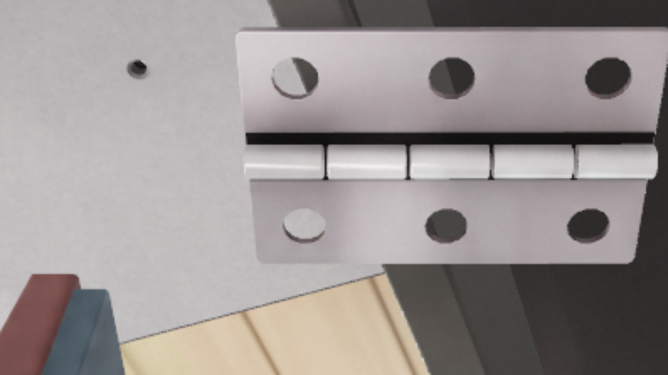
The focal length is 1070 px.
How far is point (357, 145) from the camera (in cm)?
12.8
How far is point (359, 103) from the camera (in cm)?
12.5
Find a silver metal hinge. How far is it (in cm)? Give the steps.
Position in the image: (514, 143)
Edge pixels: (246, 145), (654, 145)
Apparent size = 654 - 246 = 408 px
Physical size ≈ 4.9 cm
Distance from the camera = focal length × physical size / apparent size = 1070 × 4.9 / 408 = 12.9 cm
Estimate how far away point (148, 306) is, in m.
0.709
